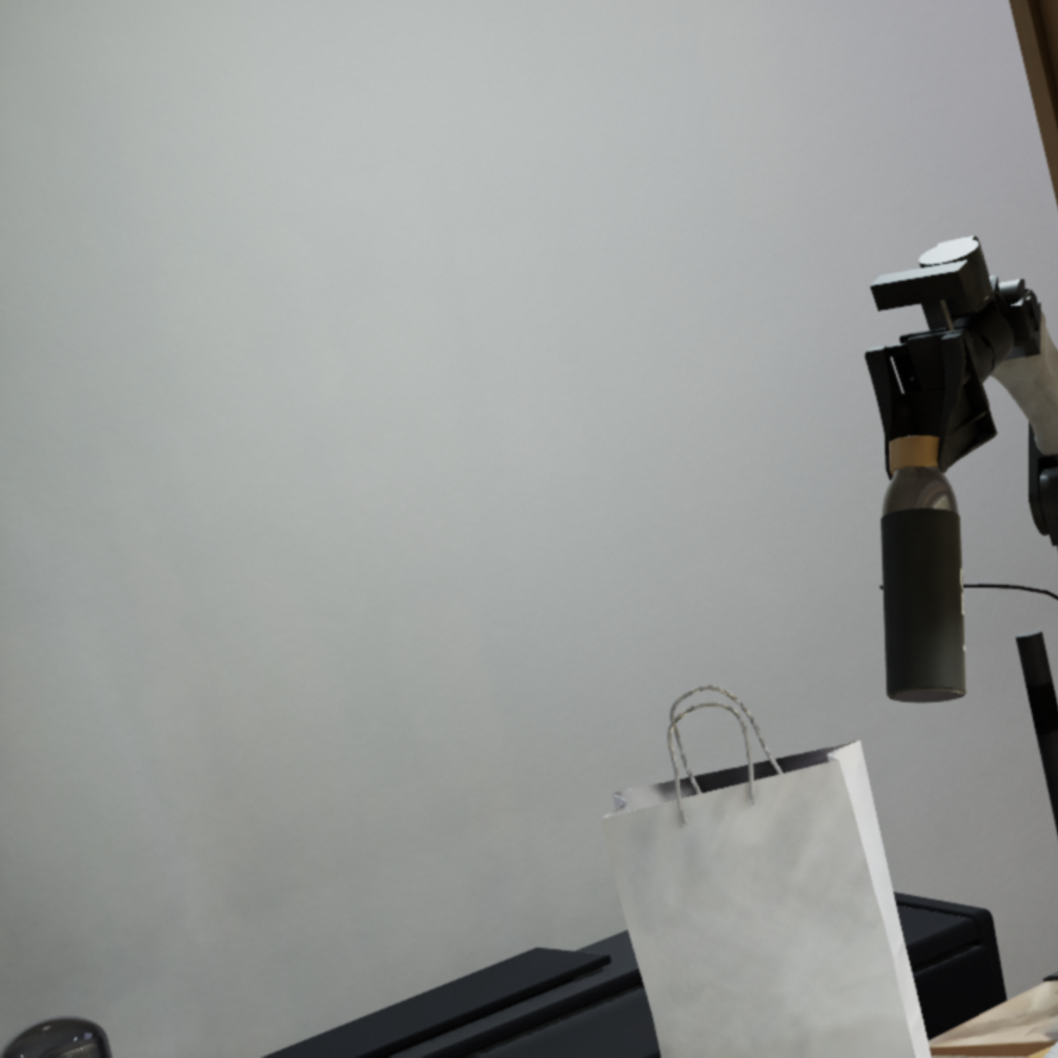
how long is the black bottle located at (937, 626)
Measure in metres.
=> Around 0.21 metres, longest side.
How wide do my fingers need to spread to hold the black bottle located at (937, 626)? Measure in metres.
=> 0.07 metres wide.
